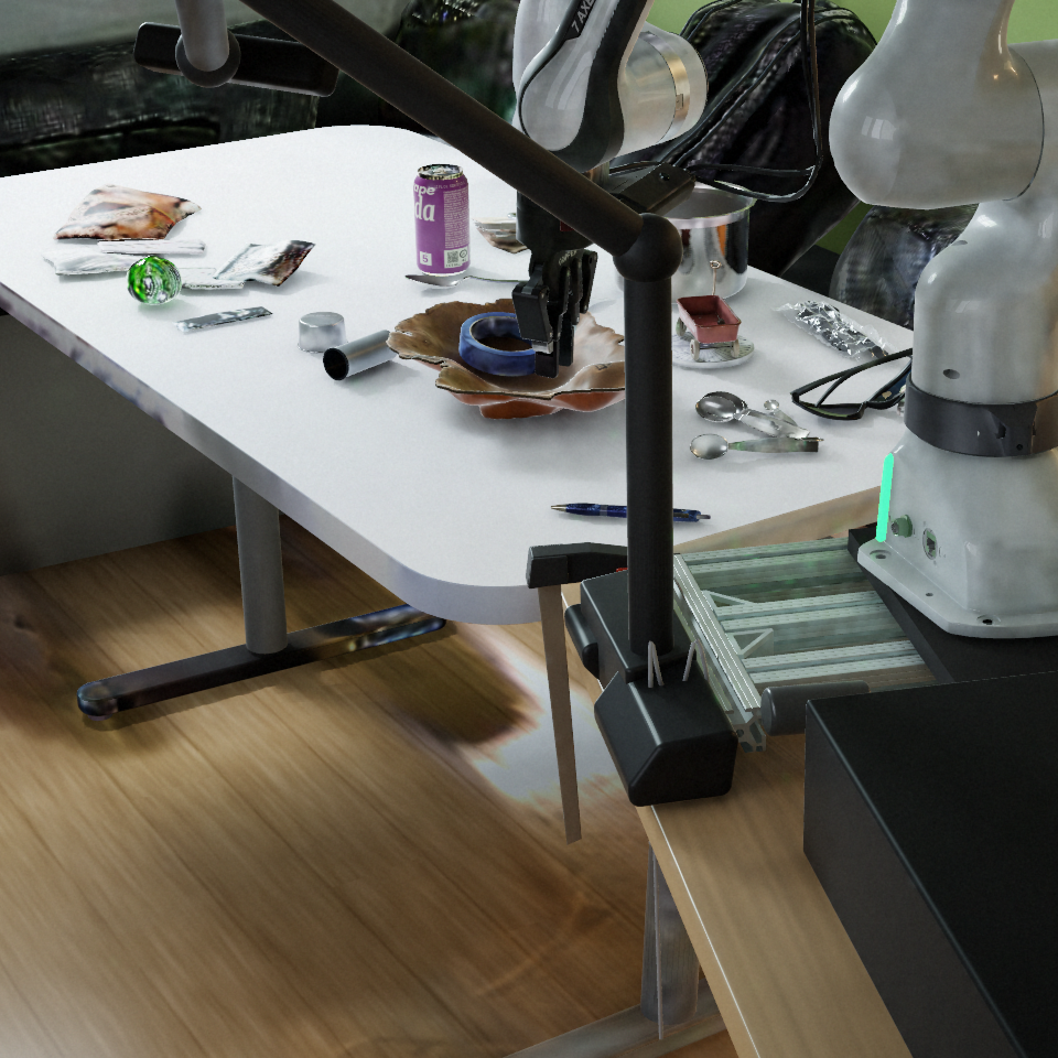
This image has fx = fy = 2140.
Prompt: Is the purple soda can @ (431, 182)'s width under 0.028 meters?
A) No
B) Yes
Response: A) No

Prompt: Please compare the brown angular fragment @ (97, 216) and the silver cylinder @ (334, 366) and say which is nearer to the camera.
A) the brown angular fragment
B) the silver cylinder
Response: B) the silver cylinder

Prompt: Depth estimate for the spoons @ (714, 405), please.
A) 7.6 meters
B) 3.2 meters
C) 2.1 meters
D) 4.9 meters
Response: C) 2.1 meters

Prompt: For this image, determine the depth of the green ball @ (162, 278).
A) 4.0 meters
B) 2.4 meters
Response: B) 2.4 meters

